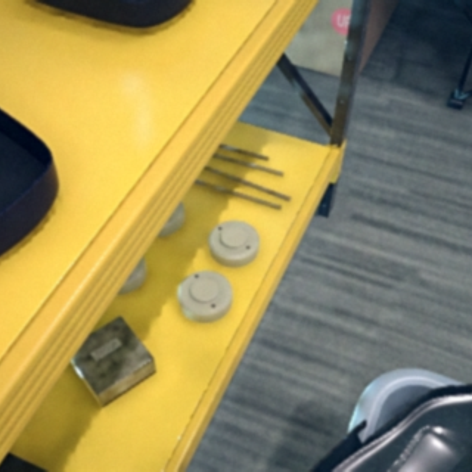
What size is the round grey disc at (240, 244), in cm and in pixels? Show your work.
Real span ≈ 9.2 cm
Edges: (207, 244), (259, 244)
Apparent span = 259 - 207 = 52 px
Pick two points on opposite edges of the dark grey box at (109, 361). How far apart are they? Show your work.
Real span ≈ 10.3 cm
Edges: (82, 380), (141, 340)
Apparent span = √((141 - 82)² + (380 - 340)²) = 71 px
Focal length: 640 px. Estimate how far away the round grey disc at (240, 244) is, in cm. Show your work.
Distance = focal length × real span / apparent span = 640 × 9.2 / 52 = 113.2 cm
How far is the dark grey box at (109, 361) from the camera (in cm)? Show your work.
Distance = focal length × real span / apparent span = 640 × 10.3 / 71 = 92.8 cm
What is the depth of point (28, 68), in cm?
61.3
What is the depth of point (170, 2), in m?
0.635
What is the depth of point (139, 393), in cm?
98.7
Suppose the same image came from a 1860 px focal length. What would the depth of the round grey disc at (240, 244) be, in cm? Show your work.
Distance = focal length × real span / apparent span = 1860 × 9.2 / 52 = 329.1 cm
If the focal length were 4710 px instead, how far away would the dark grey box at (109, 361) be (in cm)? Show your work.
Distance = focal length × real span / apparent span = 4710 × 10.3 / 71 = 683.3 cm
